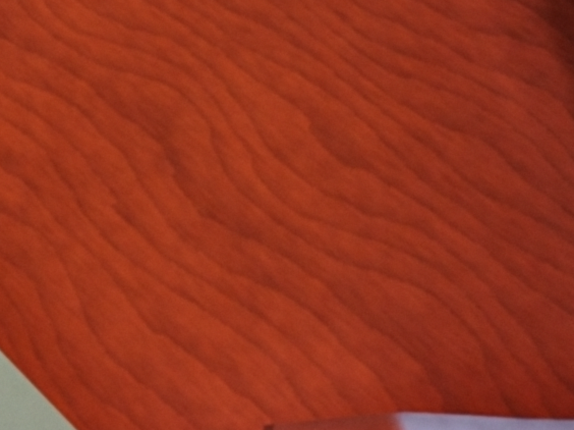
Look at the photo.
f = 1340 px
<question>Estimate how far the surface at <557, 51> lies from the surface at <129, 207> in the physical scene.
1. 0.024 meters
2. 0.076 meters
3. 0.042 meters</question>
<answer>2</answer>
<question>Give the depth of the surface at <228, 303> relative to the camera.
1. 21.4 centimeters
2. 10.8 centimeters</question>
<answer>1</answer>
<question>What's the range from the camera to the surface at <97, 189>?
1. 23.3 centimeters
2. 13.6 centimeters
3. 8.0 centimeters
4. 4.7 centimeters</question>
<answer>1</answer>
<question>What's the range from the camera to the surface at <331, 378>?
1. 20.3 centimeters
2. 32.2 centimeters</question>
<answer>1</answer>
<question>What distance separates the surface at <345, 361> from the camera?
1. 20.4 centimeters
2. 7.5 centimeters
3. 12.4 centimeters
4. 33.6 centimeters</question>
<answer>1</answer>
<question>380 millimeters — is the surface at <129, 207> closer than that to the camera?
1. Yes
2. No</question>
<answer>1</answer>
